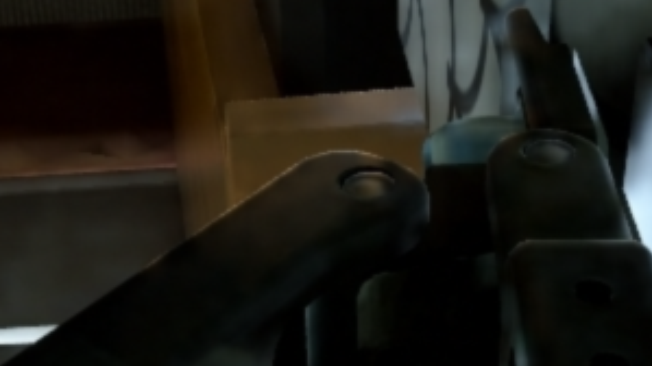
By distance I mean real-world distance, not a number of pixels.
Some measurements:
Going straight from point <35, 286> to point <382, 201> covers one hundred centimetres.
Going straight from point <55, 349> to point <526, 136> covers five centimetres.
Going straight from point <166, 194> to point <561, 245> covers one hundred twelve centimetres.
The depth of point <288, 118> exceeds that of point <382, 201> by eighteen centimetres.
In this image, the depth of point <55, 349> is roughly ten centimetres.
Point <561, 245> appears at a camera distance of ten centimetres.
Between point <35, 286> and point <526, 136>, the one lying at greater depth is point <35, 286>.
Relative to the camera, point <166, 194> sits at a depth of one hundred twenty-one centimetres.
